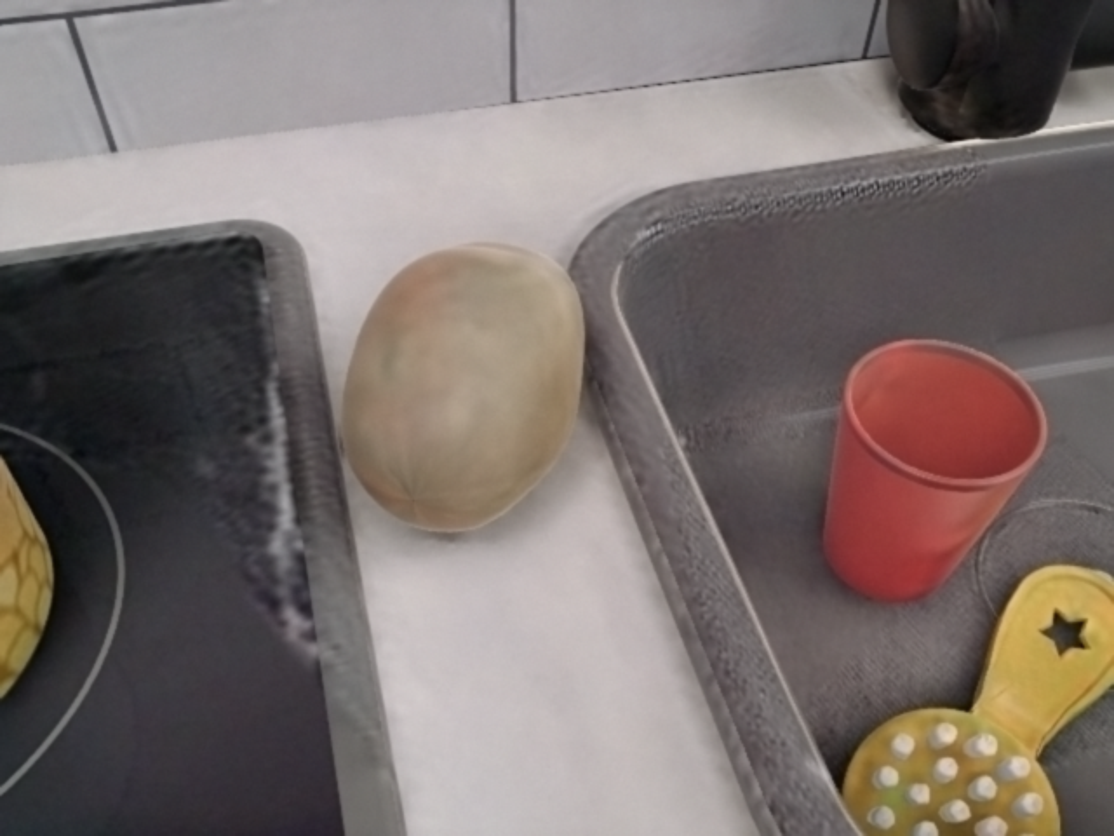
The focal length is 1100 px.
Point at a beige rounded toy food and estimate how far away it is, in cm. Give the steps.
Location: (488, 331)
Edges: (434, 530), (492, 242)
Size in pixels = √((492 − 434)² + (530 − 242)²) = 294 px
Real size ≈ 4.9 cm
Depth = focal length × real size / size in pixels = 1100 × 4.9 / 294 = 18.3 cm
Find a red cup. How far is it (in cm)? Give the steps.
Location: (911, 415)
Edges: (830, 565), (988, 355)
Size in pixels = √((988 − 830)² + (565 − 355)²) = 263 px
Real size ≈ 6.2 cm
Depth = focal length × real size / size in pixels = 1100 × 6.2 / 263 = 25.9 cm
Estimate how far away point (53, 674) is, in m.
0.167
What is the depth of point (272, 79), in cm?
26.3
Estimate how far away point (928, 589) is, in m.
0.261
